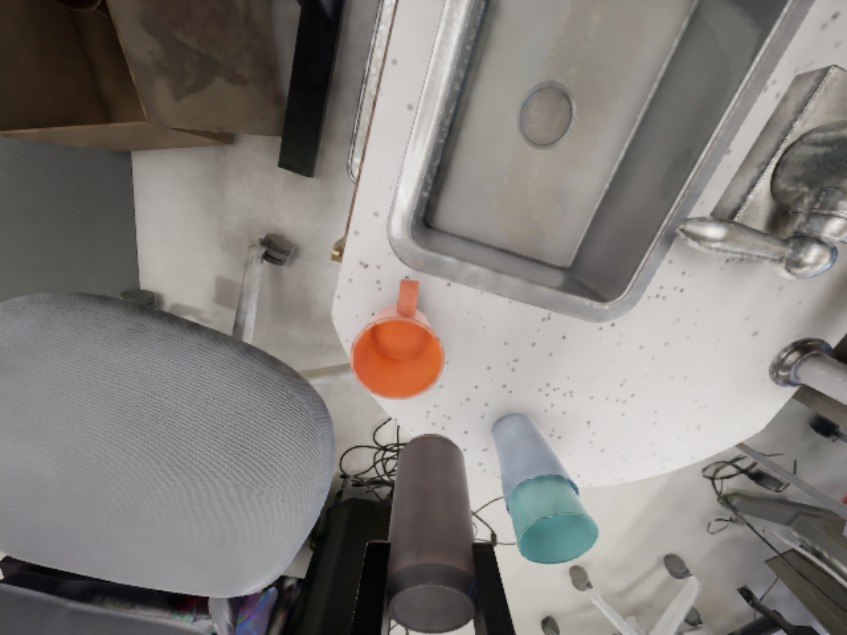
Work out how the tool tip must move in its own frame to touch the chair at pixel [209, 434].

0.251 m to the left, 0.126 m down, 0.251 m forward.

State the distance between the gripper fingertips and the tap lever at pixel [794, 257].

0.238 m.

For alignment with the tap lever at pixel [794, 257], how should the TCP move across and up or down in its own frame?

0.199 m to the right, 0.087 m up.

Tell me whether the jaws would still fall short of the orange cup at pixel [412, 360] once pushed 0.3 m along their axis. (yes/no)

No.

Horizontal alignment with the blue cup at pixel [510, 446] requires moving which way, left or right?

Right.

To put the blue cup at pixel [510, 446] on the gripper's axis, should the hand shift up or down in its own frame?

Down.

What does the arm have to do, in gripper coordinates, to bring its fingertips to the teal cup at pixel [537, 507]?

0.064 m to the right, 0.054 m down, 0.075 m forward.

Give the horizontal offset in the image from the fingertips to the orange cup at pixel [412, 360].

0.010 m to the left.

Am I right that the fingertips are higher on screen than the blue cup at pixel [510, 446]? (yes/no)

No.

